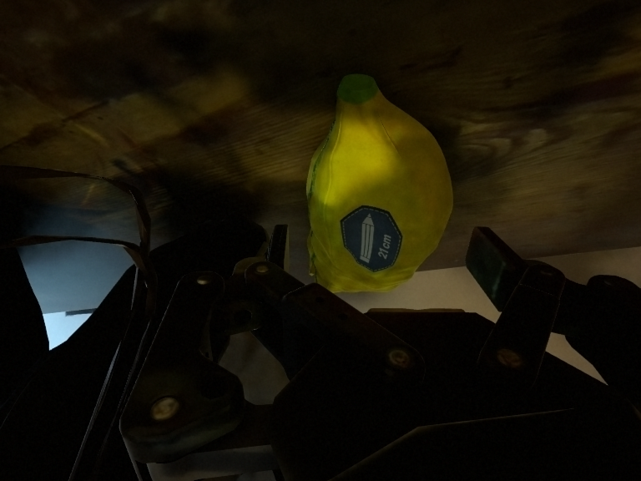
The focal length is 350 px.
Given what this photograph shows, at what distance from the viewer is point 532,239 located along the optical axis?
0.290 m

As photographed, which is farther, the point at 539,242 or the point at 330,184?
the point at 539,242

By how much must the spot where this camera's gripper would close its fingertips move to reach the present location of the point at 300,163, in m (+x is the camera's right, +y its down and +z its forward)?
(-0.040, -0.039, 0.019)

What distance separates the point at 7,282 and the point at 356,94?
0.298m

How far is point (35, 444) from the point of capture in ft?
0.402

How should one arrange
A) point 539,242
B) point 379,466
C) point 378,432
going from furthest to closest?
1. point 539,242
2. point 378,432
3. point 379,466

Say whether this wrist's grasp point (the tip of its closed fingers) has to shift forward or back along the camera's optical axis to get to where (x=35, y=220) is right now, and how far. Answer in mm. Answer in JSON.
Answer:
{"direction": "forward", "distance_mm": 92}

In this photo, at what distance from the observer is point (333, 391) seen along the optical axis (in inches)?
3.09

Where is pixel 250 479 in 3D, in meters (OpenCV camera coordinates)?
(-0.079, 0.271, 0.395)

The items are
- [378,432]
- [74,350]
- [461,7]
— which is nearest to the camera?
[378,432]

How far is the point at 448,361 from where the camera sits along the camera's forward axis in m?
0.087

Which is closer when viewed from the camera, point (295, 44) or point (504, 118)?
point (295, 44)

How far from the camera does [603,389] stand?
0.265 ft

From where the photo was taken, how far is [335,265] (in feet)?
0.722

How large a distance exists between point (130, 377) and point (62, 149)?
0.487ft

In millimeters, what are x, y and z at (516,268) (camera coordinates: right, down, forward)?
(73, 10, 130)

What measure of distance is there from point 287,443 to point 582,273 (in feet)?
1.206

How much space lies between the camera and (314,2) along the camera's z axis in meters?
0.115

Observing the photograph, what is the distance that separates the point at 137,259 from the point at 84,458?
0.084 meters

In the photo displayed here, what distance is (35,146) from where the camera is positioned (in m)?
0.186

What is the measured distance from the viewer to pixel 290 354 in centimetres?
10.7

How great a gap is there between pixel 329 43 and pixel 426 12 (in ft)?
0.113

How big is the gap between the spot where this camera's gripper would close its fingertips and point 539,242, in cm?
19.8

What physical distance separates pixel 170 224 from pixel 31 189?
8.7cm

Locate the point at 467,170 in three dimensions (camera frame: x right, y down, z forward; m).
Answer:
(0.085, -0.040, 0.201)

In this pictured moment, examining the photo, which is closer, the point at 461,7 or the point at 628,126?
the point at 461,7

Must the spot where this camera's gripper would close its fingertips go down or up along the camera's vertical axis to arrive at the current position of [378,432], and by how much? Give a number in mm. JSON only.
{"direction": "down", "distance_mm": 42}
